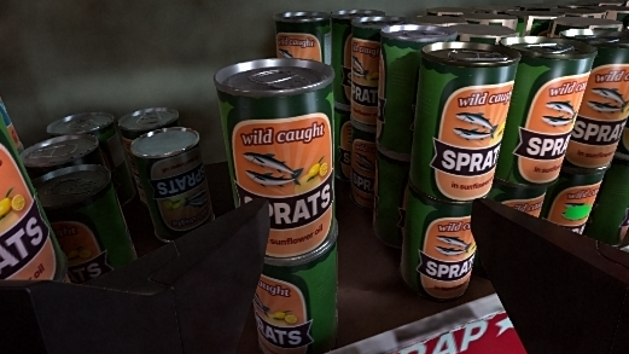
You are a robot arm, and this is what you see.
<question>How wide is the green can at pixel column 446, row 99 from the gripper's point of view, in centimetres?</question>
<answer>roughly 4.9 centimetres</answer>
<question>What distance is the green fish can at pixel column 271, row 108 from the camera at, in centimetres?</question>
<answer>roughly 14.1 centimetres</answer>
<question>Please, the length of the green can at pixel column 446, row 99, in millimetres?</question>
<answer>roughly 101 millimetres</answer>
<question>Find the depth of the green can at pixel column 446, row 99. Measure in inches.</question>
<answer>roughly 7.6 inches</answer>
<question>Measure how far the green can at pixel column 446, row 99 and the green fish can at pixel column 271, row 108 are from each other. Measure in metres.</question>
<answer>roughly 0.100 metres</answer>
